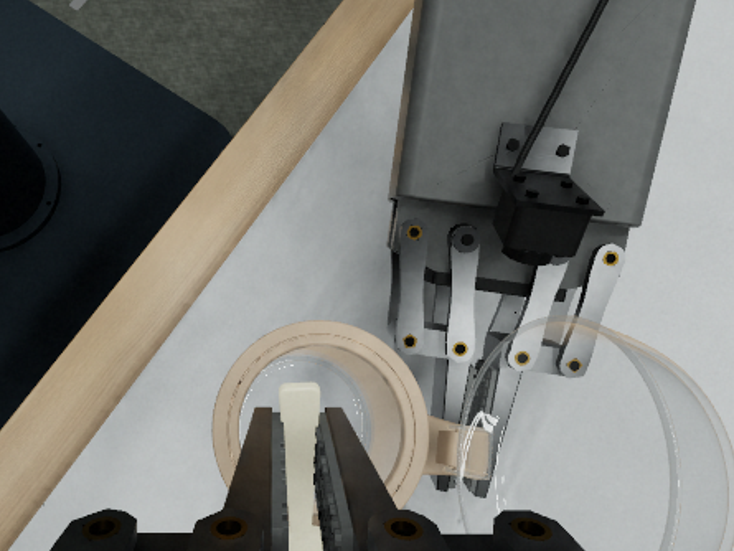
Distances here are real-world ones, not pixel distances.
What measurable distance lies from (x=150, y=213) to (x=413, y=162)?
588 mm

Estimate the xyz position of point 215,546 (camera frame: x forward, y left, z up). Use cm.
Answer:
(7.7, 2.3, -4.1)

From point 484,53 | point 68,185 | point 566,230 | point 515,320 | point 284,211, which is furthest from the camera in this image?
point 68,185

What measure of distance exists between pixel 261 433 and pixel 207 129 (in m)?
0.711

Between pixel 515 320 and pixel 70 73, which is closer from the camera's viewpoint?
pixel 515 320

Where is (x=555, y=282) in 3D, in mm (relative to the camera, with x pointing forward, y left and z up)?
(228, -71, -3)

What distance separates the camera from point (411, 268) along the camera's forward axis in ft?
0.731

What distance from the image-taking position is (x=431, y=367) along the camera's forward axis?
308mm

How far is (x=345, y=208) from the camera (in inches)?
12.67

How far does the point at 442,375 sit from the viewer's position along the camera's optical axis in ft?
0.779

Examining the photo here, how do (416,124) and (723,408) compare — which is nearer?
(416,124)

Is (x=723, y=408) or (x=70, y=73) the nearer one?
(x=723, y=408)

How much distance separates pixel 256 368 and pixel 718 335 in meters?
0.283

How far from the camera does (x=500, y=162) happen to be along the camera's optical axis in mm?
215

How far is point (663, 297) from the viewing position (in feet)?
1.144

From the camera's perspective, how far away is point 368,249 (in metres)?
0.318

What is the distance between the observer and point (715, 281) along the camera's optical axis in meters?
0.358

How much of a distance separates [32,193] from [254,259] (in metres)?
0.512

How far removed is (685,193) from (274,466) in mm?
343

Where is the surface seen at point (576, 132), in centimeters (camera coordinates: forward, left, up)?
(21.7, -7.4, 5.2)

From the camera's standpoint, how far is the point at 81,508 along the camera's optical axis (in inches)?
9.81

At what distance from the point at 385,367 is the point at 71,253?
0.621m

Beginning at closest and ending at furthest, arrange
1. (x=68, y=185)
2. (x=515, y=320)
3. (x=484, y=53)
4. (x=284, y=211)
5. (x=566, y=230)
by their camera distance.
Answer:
(x=566, y=230) → (x=484, y=53) → (x=515, y=320) → (x=284, y=211) → (x=68, y=185)
